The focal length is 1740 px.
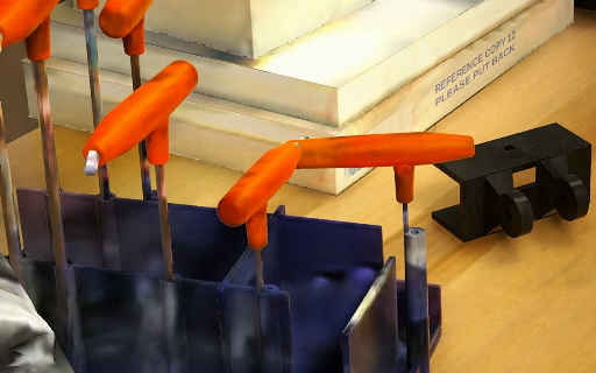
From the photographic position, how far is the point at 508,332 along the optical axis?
0.78 metres

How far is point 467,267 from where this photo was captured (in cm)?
83.1

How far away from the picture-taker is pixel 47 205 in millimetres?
764

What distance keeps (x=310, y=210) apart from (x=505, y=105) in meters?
0.17

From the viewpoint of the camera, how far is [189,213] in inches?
29.36

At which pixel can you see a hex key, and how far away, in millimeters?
[139, 114], 632 millimeters

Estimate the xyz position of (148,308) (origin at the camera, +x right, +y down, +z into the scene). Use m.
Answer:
(-0.060, 0.049, 0.699)

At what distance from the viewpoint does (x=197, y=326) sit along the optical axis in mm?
695

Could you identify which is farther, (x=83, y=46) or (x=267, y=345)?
(x=83, y=46)

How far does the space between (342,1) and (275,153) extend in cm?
30.7

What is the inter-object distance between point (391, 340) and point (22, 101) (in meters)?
0.65

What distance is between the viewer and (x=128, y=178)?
0.93m

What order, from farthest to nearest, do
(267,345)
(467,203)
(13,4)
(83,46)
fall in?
(83,46) → (467,203) → (267,345) → (13,4)

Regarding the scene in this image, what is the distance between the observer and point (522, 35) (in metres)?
1.05

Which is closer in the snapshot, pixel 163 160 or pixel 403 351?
pixel 163 160

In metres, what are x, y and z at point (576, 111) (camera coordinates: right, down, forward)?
(0.158, -0.043, 0.985)

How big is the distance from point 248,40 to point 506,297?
0.683 feet

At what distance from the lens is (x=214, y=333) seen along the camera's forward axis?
694 mm
